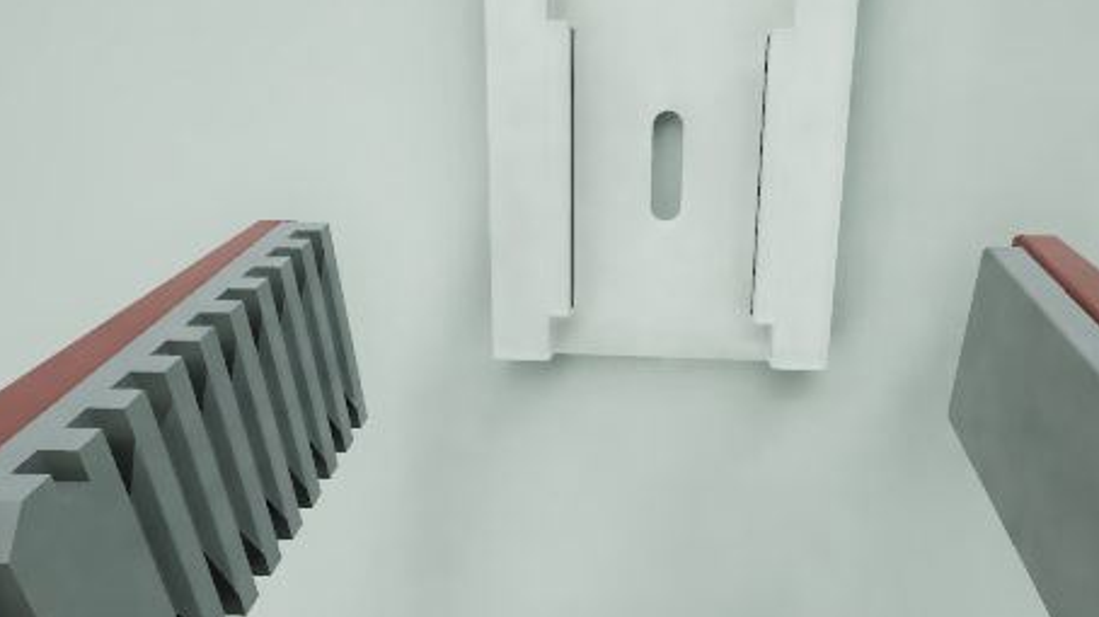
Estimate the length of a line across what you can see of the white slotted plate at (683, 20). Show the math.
True size ≈ 4.1 cm
Edges: (486, 82), (852, 82)
Apparent size = 852 - 486 = 366 px
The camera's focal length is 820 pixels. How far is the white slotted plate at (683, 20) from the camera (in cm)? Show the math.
Distance from the camera = focal length * true size / apparent size = 820 * 4.1 / 366 = 9.2 cm
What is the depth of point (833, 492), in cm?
11.1
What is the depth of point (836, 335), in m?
0.106
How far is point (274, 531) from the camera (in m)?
0.065
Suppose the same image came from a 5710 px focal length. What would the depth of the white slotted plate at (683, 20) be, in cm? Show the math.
Distance from the camera = focal length * true size / apparent size = 5710 * 4.1 / 366 = 64.0 cm
